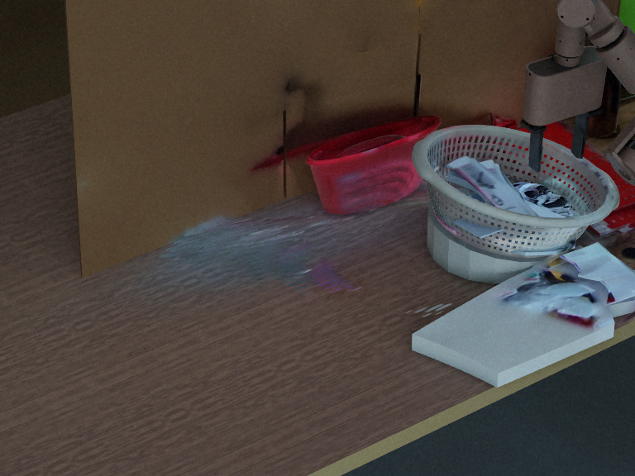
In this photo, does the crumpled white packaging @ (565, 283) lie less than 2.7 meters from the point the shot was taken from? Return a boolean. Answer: False
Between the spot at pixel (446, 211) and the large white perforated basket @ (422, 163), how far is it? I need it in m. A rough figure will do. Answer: 0.1 meters.
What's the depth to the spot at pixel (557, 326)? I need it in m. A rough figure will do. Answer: 3.4 meters.
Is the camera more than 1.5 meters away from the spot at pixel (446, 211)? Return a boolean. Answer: True
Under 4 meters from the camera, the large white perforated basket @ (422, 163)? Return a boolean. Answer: True
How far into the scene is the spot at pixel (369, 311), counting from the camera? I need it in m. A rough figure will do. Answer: 3.4 meters.
